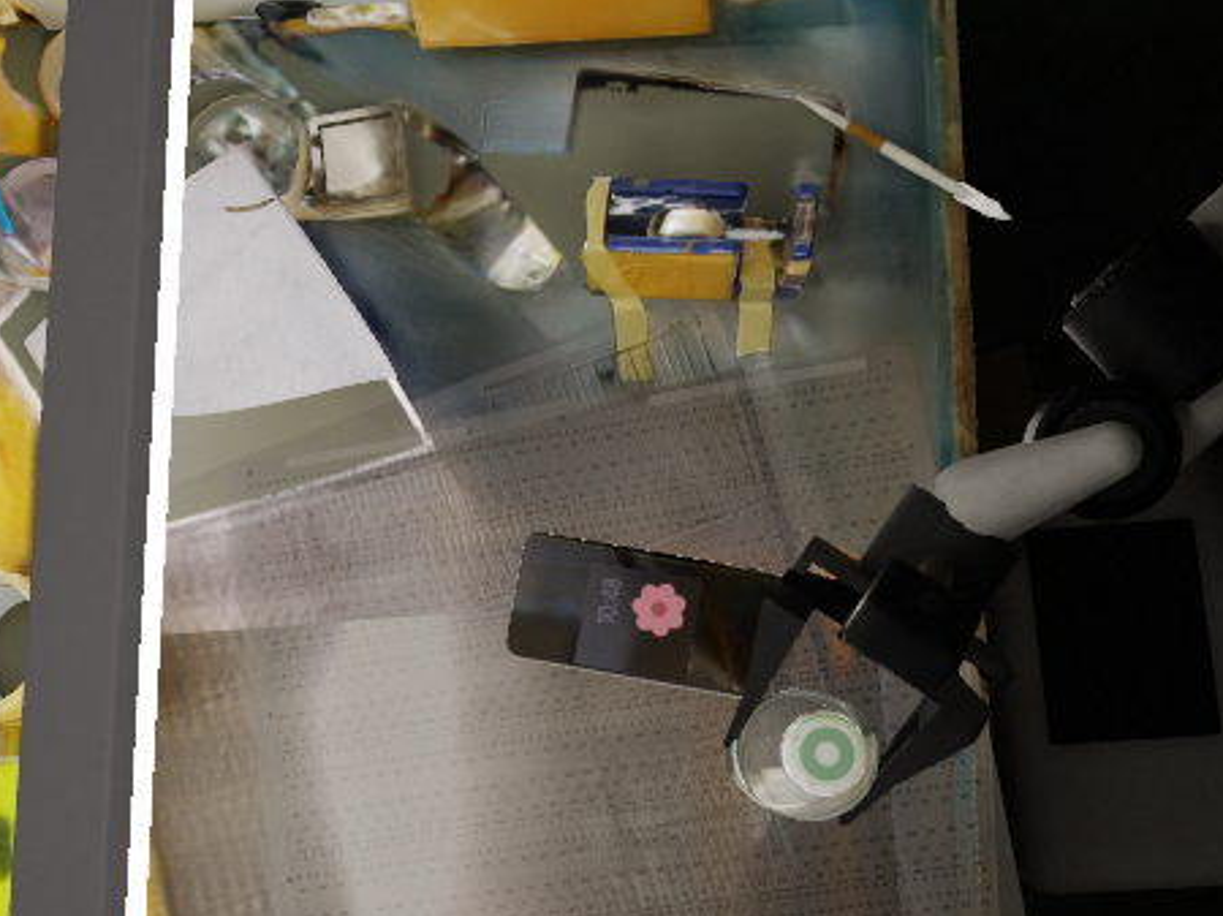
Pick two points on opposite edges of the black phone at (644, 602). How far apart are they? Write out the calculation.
Actual span: about 7.6 cm
Edge pixels: (631, 679), (653, 551)
Span in pixels = sqrt((653 - 631)^2 + (679 - 551)^2) = 130 px
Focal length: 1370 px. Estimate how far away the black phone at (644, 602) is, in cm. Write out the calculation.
Distance = focal length * actual span / span in pixels = 1370 * 7.6 / 130 = 80.1 cm
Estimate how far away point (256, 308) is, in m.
0.867
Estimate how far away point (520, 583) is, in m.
0.817
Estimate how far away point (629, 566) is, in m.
0.811
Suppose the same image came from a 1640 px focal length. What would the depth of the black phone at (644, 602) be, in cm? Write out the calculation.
Distance = focal length * actual span / span in pixels = 1640 * 7.6 / 130 = 95.9 cm
